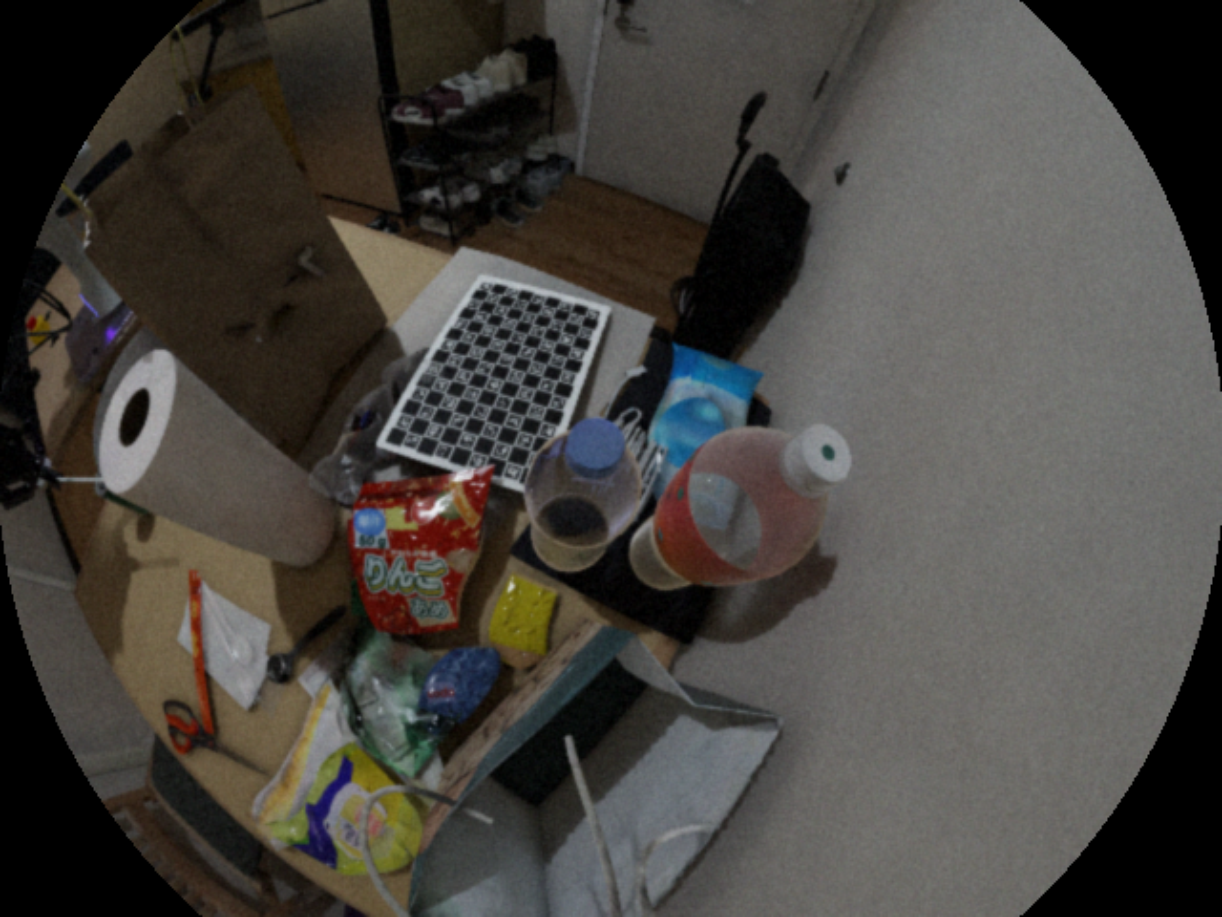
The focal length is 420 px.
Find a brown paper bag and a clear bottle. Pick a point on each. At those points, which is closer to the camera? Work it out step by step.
Brown paper bag: pixel (224, 256), depth ≈ 25.5 cm
Clear bottle: pixel (600, 470), depth ≈ 21.4 cm
Depths: 21.4 < 25.5
Closer to the camera: clear bottle
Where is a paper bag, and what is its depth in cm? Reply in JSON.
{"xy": [596, 801], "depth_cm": 27.4}
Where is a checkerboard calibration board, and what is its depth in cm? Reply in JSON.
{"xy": [518, 375], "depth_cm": 49.3}
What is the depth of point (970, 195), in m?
0.207
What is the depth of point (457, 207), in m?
1.413
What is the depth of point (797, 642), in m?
0.246
